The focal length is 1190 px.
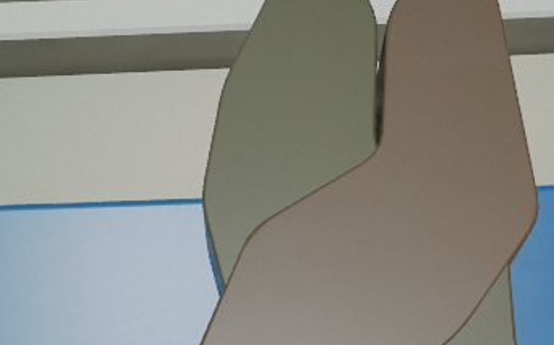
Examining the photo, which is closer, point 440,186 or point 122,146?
point 440,186

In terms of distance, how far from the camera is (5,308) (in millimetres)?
259

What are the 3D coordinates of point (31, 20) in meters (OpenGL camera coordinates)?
(-0.143, 0.089, -0.699)

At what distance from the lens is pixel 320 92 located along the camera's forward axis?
0.360 ft

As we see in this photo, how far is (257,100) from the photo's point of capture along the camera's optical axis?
0.358 ft

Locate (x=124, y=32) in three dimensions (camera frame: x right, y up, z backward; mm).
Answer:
(-90, 82, -703)

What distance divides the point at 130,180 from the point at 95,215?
19.50 inches

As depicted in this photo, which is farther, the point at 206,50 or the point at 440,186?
the point at 206,50

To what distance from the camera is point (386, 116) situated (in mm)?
109

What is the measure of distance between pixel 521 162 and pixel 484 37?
1.3 cm

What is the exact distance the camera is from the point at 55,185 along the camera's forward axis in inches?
29.62

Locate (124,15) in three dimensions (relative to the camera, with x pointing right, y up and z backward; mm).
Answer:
(-90, 93, -703)

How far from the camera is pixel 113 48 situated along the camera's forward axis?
2.381 feet

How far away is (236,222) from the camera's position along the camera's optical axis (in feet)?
0.342

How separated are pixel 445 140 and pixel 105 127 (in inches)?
26.28

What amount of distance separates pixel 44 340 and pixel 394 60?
0.542 ft

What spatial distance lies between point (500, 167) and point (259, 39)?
0.026 metres

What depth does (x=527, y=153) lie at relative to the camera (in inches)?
4.23

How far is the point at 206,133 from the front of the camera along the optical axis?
76.6cm
